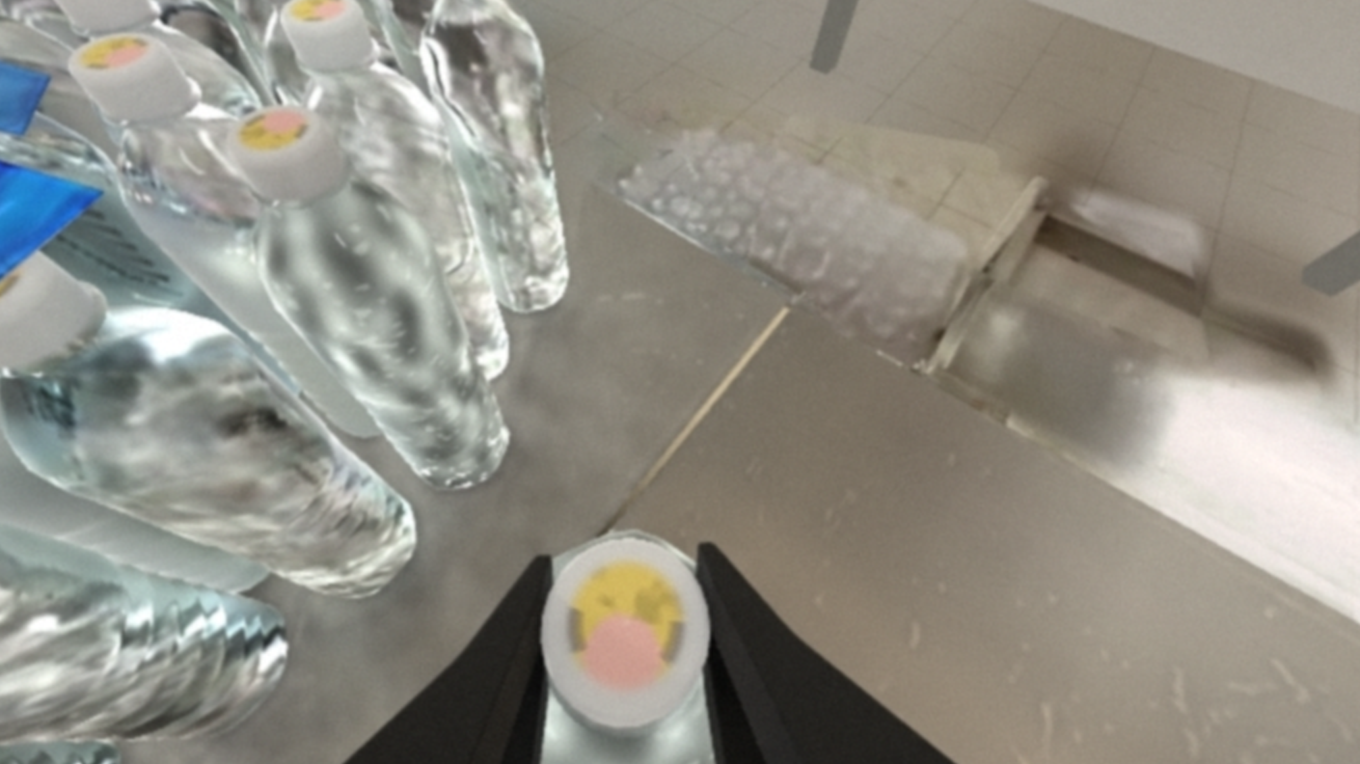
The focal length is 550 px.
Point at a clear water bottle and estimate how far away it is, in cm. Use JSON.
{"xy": [364, 277], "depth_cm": 19.2}
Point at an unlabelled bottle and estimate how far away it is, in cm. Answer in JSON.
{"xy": [125, 644], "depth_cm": 20.0}
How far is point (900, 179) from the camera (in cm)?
143.2
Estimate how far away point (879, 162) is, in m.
1.466
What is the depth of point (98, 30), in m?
0.216
